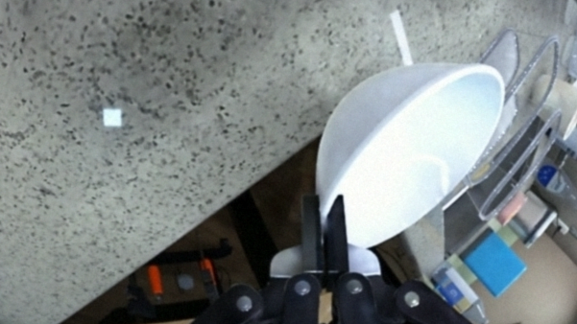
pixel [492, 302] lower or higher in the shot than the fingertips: lower
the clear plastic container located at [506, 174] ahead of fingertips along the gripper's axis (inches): 5.2
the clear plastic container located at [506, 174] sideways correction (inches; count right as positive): +9.7
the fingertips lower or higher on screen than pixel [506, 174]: lower
